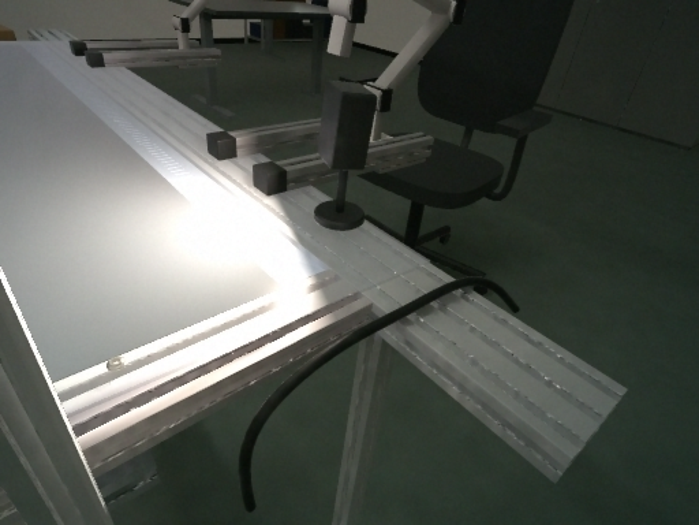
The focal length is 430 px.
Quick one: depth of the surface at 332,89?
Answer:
around 39.5 centimetres
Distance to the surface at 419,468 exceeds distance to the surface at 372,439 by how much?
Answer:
around 53.3 centimetres
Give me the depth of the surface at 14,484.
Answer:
around 18.9 centimetres
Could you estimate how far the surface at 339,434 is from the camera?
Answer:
around 113.7 centimetres
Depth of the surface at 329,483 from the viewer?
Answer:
around 102.7 centimetres
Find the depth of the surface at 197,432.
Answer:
around 110.1 centimetres
